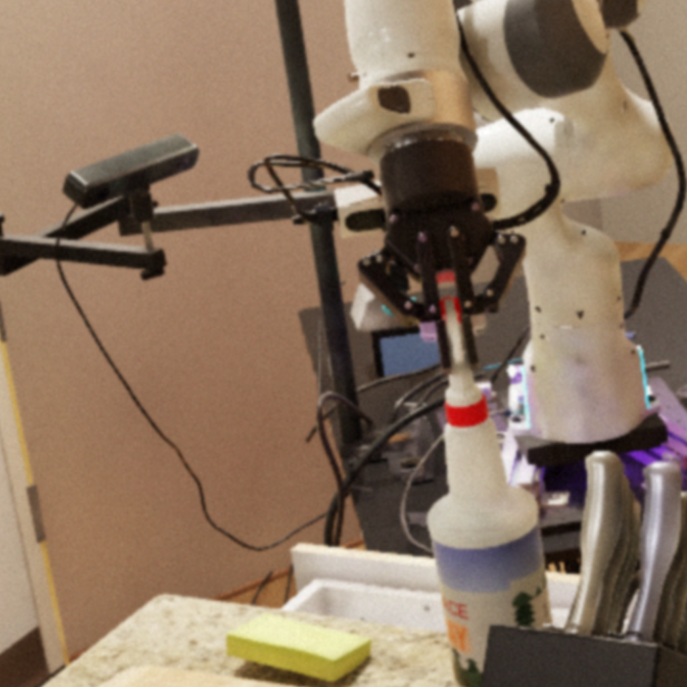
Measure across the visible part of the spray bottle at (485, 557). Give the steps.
Actual size ≈ 8.5 cm
Edge pixels: (435, 566), (542, 548)
Size in pixels = √((542 − 435)² + (566 − 548)²) = 109 px
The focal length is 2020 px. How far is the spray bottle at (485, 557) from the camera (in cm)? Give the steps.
Depth = focal length × actual size / size in pixels = 2020 × 8.5 / 109 = 157.5 cm
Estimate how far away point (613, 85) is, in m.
2.228
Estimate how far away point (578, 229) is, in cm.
234.2
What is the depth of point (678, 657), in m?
1.393
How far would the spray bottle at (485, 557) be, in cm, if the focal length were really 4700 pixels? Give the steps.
Depth = focal length × actual size / size in pixels = 4700 × 8.5 / 109 = 366.5 cm
